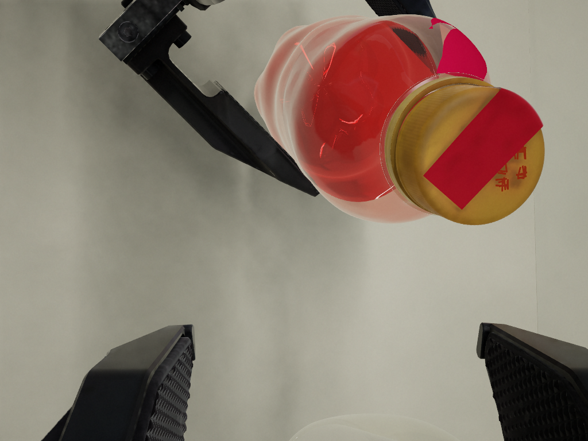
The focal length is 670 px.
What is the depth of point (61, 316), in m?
0.259
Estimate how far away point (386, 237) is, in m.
0.327
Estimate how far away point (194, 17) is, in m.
0.304
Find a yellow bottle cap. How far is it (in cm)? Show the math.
Pixel: (484, 142)
Edges: (395, 155), (544, 155)
Size in pixels = 544 − 395 = 149 px
True size ≈ 3.1 cm
Distance = focal length × true size ÷ size in pixels = 670 × 3.1 ÷ 149 = 13.9 cm
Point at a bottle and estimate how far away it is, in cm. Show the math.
Pixel: (347, 118)
Edges: (326, 199), (404, 14)
Size in pixels = √((404 − 326)² + (199 − 14)²) = 201 px
True size ≈ 5.4 cm
Distance = focal length × true size ÷ size in pixels = 670 × 5.4 ÷ 201 = 18.0 cm
